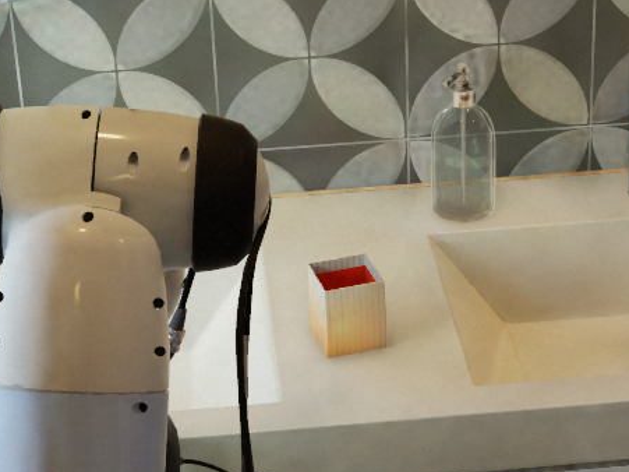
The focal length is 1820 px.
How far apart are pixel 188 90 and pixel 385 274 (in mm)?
328

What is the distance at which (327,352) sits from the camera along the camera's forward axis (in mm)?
1859

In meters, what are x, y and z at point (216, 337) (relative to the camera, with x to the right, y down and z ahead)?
(-0.111, 0.115, 2.070)

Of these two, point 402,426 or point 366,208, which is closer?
point 402,426

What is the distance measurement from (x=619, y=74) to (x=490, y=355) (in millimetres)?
418

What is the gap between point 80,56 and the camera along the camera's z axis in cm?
209.3

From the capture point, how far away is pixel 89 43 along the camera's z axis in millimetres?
2087

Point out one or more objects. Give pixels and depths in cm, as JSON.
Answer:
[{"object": "small box", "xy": [350, 316], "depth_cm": 184.6}, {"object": "clear soap dispenser", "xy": [465, 134], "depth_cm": 206.4}]

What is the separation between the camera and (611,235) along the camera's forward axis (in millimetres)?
2119

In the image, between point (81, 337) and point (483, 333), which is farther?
point (483, 333)

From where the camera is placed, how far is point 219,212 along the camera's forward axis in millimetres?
1143

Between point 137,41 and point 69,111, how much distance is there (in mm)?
939

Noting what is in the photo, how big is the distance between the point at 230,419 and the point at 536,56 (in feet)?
2.10

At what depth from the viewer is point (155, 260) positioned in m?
1.09

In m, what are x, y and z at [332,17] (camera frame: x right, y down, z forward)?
(0.021, -0.252, 2.097)

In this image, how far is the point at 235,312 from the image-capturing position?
2.06 metres

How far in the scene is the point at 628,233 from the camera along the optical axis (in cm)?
212.0
